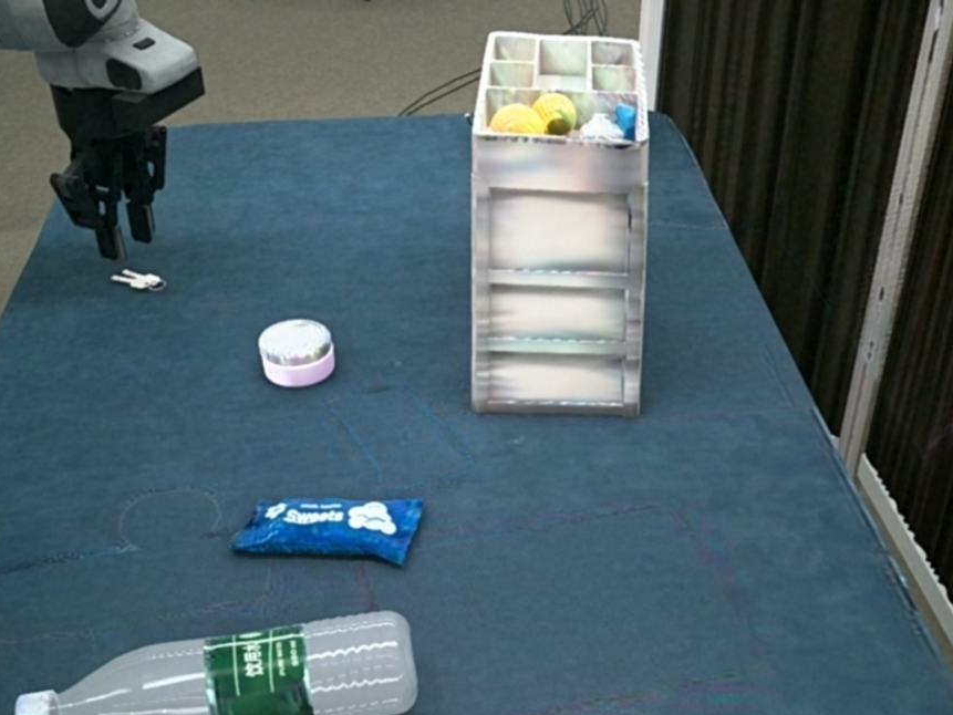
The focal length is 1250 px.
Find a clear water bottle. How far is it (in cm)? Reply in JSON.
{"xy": [197, 713], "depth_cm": 71.0}
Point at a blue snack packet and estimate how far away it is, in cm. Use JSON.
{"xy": [379, 520], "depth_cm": 89.5}
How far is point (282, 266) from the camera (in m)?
1.222
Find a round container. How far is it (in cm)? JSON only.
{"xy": [276, 374], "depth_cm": 105.0}
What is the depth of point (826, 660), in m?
0.809
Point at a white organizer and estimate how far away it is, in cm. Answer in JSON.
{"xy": [541, 343], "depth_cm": 98.3}
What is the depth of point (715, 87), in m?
1.875
